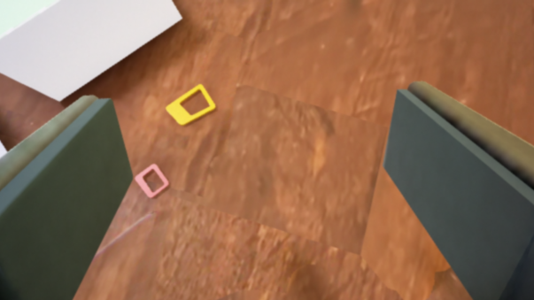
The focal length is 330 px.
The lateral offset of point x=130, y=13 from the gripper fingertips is 7 centimeters left.
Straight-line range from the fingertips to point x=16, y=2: 15 centimeters.
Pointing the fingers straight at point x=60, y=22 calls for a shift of 9 centimeters left and 1 centimeter up.
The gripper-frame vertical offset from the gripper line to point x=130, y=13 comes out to 1 centimeter up.
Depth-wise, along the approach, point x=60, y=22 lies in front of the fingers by 11 centimeters.
